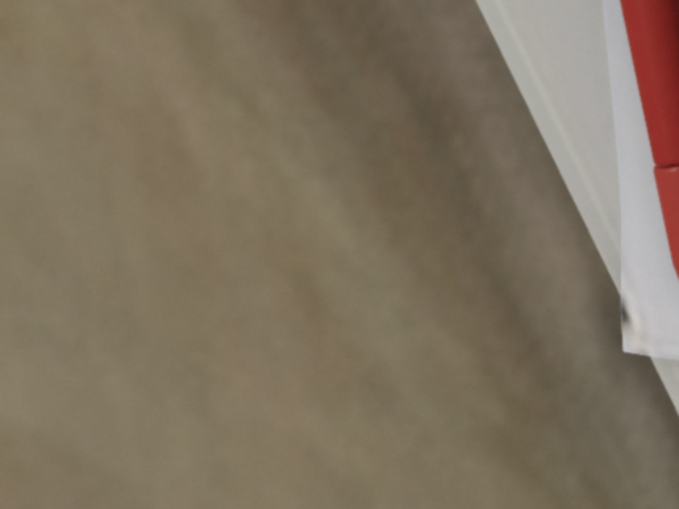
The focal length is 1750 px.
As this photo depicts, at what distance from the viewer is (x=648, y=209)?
0.992 ft

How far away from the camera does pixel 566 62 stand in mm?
310

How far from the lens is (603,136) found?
1.013ft

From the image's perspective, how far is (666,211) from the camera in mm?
286
